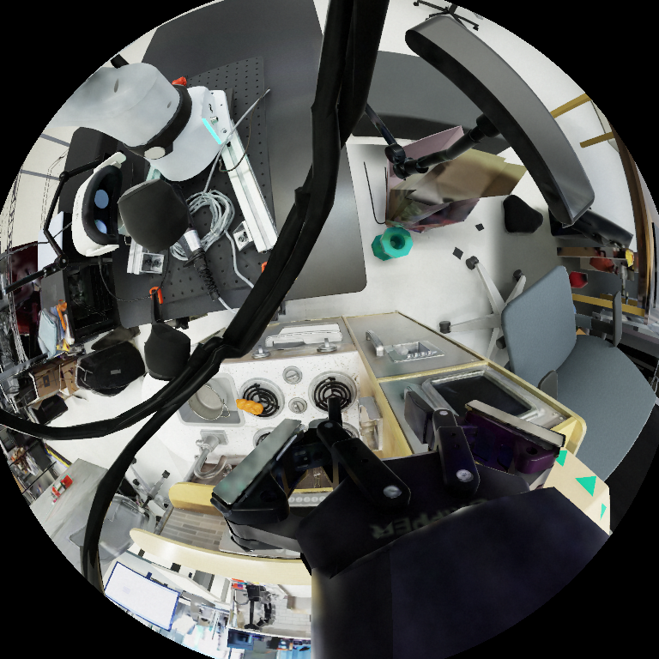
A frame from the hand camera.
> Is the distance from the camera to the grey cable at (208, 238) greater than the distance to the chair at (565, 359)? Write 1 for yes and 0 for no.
0
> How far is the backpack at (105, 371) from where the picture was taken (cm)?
92.0 cm
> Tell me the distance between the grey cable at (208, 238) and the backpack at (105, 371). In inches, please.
48.5 in
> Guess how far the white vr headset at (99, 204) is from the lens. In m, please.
0.287 m
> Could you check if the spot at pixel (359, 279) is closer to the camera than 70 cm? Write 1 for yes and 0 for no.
1
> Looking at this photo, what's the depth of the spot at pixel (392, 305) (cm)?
116.9 cm
